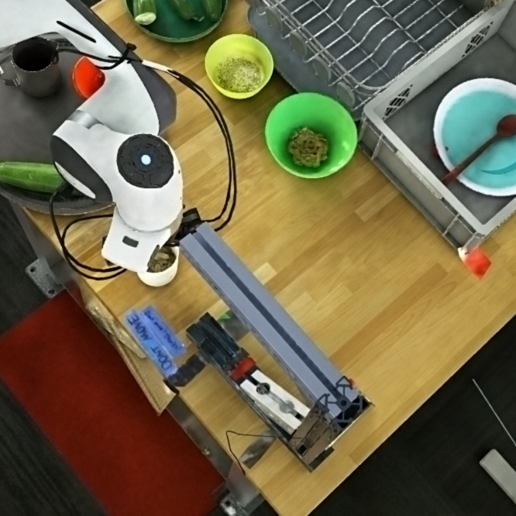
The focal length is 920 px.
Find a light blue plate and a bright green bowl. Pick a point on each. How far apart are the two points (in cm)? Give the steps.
Light blue plate: at (462, 115), depth ≈ 166.7 cm
Bright green bowl: at (306, 108), depth ≈ 160.9 cm
Difference in the image plane ≈ 28.0 cm
Depth difference = 166.7 - 160.9 = 5.8 cm
Straight-line distance = sqrt(difference in the image plane^2 + depth difference^2) = sqrt(28.0^2 + 5.8^2) = 28.6 cm
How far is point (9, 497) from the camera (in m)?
2.030
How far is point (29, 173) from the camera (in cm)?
147.7
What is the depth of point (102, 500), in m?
2.057
